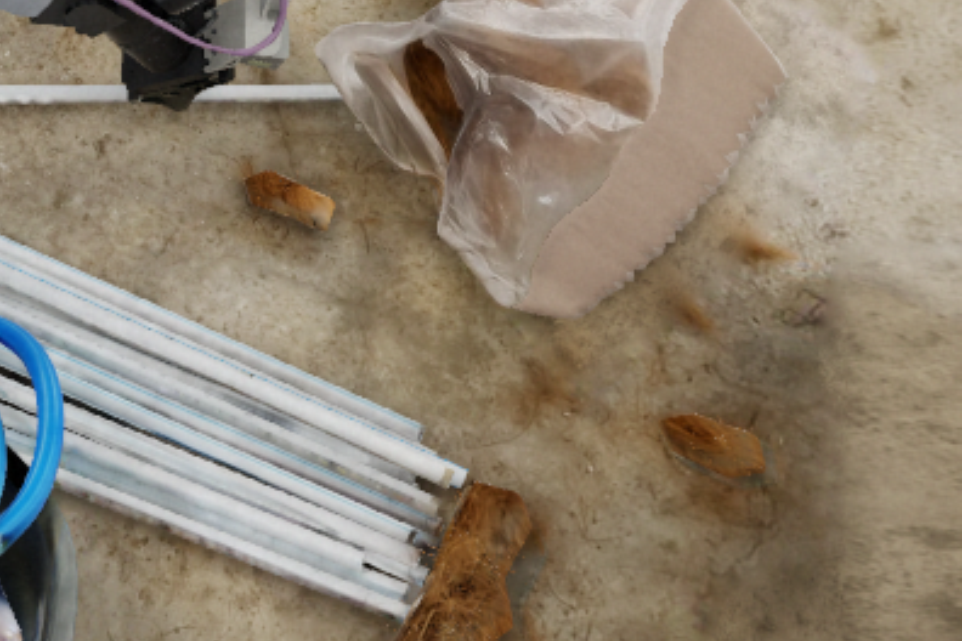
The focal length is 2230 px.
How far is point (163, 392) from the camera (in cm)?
191.4
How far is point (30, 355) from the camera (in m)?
1.806
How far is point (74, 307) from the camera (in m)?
1.934
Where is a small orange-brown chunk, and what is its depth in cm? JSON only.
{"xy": [737, 457], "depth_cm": 188.8}
